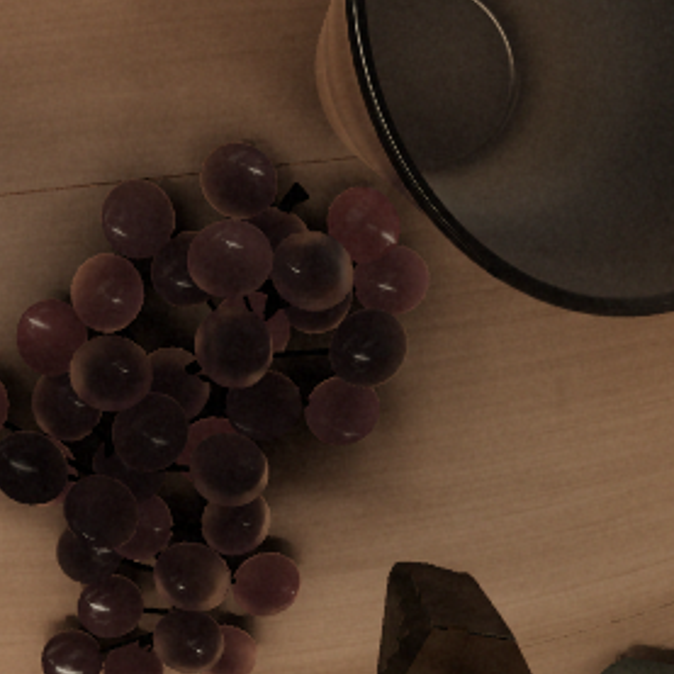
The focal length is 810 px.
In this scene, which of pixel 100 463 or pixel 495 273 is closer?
pixel 495 273

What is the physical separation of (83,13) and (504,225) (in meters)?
0.105

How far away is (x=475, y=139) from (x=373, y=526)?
10.1cm

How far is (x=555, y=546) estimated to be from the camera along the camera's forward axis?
222 mm

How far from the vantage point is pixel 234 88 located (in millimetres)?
175

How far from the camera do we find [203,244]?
0.157 m

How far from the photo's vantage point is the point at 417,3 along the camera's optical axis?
0.175m

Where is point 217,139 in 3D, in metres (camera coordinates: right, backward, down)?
(-0.027, -0.177, -0.044)

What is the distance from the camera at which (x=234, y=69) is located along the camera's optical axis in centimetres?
17.4

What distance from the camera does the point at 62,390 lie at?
0.560 ft

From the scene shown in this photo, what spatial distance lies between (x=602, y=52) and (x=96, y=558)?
0.157m

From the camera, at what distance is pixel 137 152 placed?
17.5 centimetres

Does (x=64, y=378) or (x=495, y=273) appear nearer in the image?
(x=495, y=273)

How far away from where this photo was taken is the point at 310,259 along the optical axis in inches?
6.27

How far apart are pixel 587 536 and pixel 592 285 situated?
144 millimetres

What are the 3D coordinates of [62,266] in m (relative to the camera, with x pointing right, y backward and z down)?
(-0.063, -0.178, -0.015)
